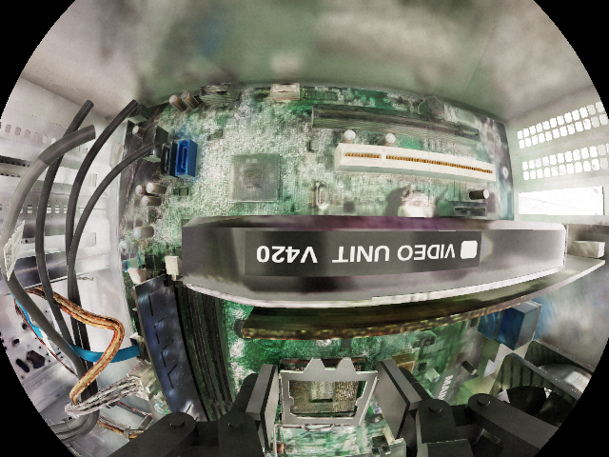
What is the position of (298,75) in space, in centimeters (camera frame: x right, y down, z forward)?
(-0.3, -7.2, 8.8)

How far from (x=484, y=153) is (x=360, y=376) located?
0.139m

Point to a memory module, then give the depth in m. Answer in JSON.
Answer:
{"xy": [166, 329], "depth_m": 0.080}

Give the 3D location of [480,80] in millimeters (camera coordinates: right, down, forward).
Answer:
(85, -71, 66)

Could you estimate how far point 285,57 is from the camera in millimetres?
74

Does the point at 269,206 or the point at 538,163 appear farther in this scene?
the point at 538,163

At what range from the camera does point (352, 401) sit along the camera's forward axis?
0.099 metres

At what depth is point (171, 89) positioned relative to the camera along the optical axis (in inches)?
3.36

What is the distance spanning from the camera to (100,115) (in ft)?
0.281

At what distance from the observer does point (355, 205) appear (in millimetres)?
97

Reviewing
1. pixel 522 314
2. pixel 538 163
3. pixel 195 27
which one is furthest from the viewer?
pixel 538 163

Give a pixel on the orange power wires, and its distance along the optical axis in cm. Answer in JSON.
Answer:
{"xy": [114, 324], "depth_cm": 7.2}

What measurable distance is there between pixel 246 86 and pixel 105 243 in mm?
127

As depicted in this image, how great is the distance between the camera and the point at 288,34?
6.0cm

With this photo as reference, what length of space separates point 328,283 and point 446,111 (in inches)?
4.94

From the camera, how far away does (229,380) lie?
0.098 meters

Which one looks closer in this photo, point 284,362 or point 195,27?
point 195,27

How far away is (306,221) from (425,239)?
16mm

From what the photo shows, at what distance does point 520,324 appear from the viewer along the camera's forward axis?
71 mm
